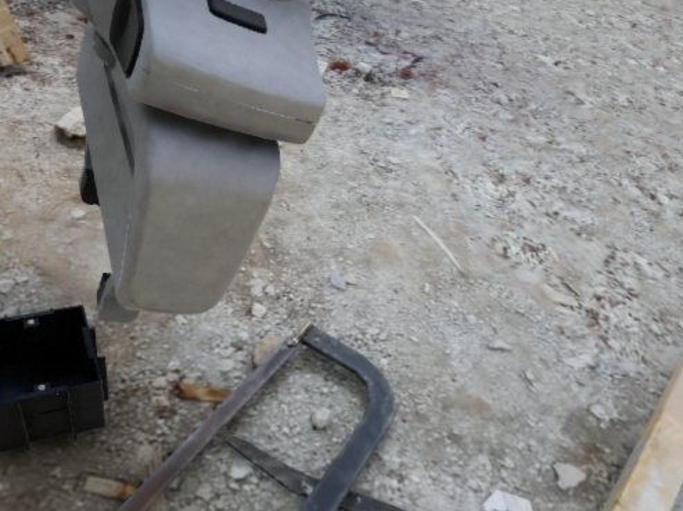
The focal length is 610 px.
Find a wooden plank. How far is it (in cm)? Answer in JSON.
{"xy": [4, 45], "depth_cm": 61.2}
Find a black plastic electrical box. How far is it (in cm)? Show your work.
Position in the image: (47, 384)
Opposite edges: (27, 314), (48, 437)
Size in pixels = sqrt((48 - 27)^2 + (437 - 314)^2) = 125 px
True size: about 7.6 cm
Depth = focal length * true size / size in pixels = 610 * 7.6 / 125 = 37.1 cm
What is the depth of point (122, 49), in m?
0.195
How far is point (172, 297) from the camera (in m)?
0.222
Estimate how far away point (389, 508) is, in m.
0.369
